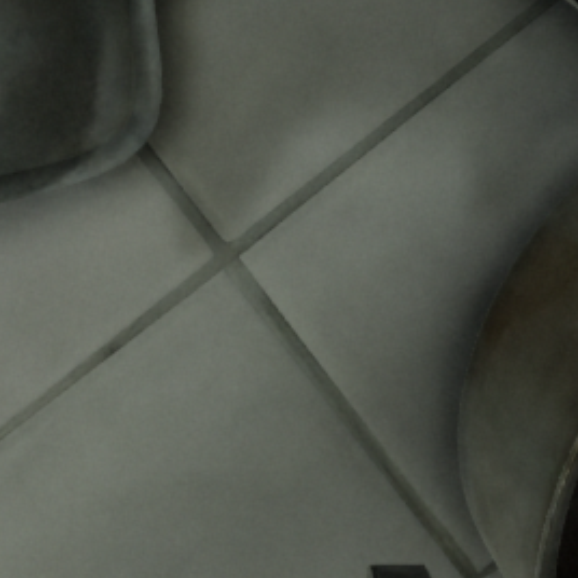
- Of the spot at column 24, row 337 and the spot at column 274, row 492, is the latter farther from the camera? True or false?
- True
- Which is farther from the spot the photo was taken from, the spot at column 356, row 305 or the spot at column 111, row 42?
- The spot at column 356, row 305
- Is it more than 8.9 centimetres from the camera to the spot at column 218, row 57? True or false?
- True
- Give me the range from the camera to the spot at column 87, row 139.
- 19 centimetres
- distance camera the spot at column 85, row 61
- 18 centimetres
